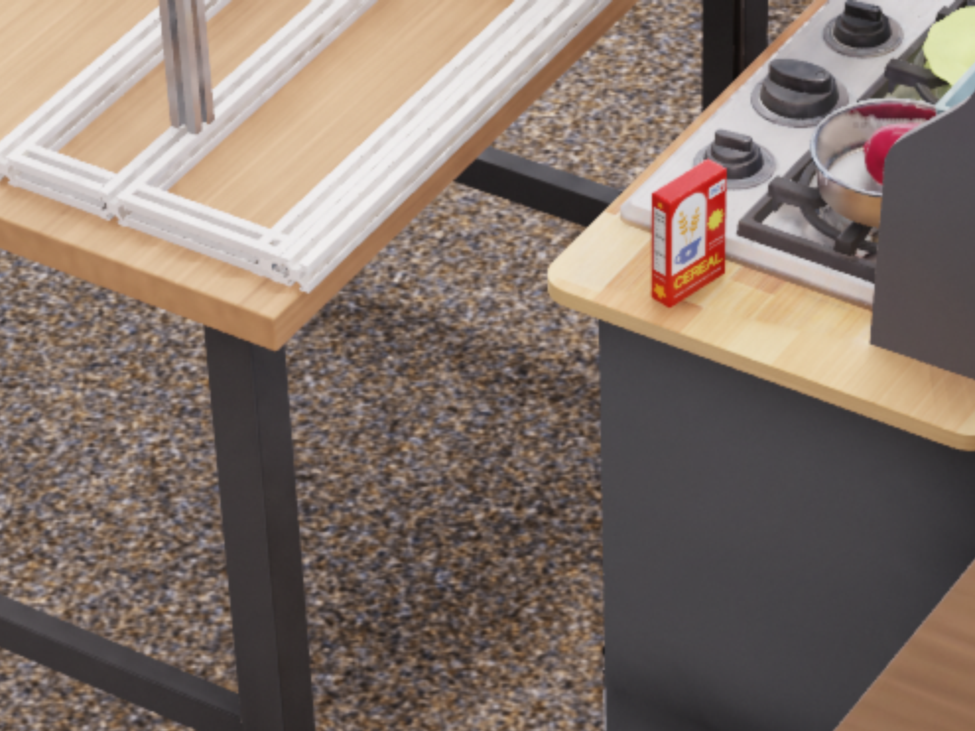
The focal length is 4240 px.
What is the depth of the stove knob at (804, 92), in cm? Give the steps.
True span ≈ 4.6 cm
Endpoints: (764, 79), (837, 103)
Span in pixels = √((837 - 764)² + (103 - 79)²) = 77 px
Distance from the camera = focal length · true span / span in pixels = 4240 · 4.6 / 77 = 253.3 cm
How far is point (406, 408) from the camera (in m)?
3.223
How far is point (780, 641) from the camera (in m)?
2.599
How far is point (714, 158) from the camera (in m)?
2.510
